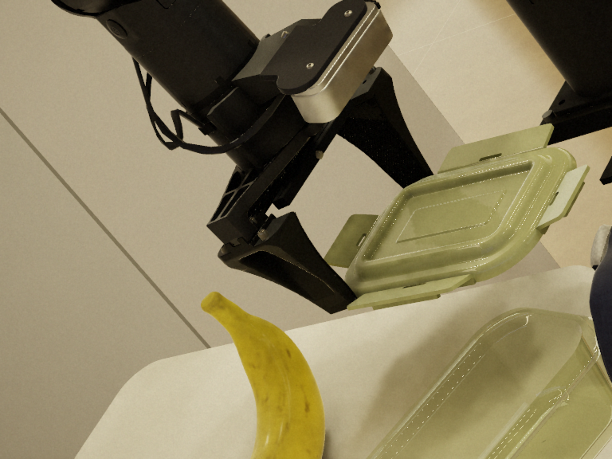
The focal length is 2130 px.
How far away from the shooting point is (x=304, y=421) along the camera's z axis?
3.967ft

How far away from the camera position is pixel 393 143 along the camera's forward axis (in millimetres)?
1232

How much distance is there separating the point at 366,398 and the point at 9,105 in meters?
0.616

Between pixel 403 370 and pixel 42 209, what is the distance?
592mm

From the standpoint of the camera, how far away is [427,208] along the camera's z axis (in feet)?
3.930

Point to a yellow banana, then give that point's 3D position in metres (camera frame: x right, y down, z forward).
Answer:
(275, 362), at (-0.018, 0.077, 1.227)

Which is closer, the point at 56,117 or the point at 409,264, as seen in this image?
the point at 409,264

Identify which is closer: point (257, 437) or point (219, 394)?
point (257, 437)

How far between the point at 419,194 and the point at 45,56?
65.2cm

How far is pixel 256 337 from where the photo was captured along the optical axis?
123.5 centimetres

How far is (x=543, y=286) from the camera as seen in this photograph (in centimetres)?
121.6

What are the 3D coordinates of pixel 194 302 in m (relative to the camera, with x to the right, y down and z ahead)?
(-0.097, 0.063, 1.851)

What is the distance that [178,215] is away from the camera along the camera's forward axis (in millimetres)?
1859

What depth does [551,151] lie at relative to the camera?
1.162 meters

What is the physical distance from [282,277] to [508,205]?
5.32 inches

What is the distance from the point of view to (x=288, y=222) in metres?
1.146

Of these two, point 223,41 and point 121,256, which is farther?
point 121,256

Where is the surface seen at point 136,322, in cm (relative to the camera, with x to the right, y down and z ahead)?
(-14.3, 7.9, 180.1)
